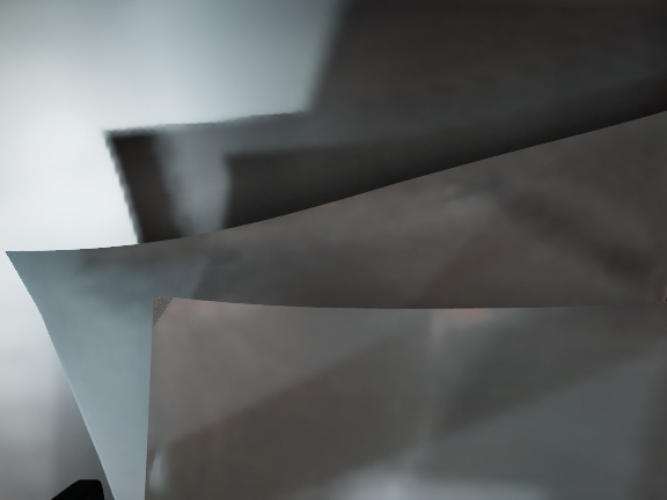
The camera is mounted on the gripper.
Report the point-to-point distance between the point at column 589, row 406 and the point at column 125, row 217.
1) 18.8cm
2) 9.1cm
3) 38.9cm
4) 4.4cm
2

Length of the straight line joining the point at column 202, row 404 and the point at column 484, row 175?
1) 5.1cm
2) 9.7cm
1

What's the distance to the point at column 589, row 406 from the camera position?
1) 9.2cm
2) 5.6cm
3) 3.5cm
1

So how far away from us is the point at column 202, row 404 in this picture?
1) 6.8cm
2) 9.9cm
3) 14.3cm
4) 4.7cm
2

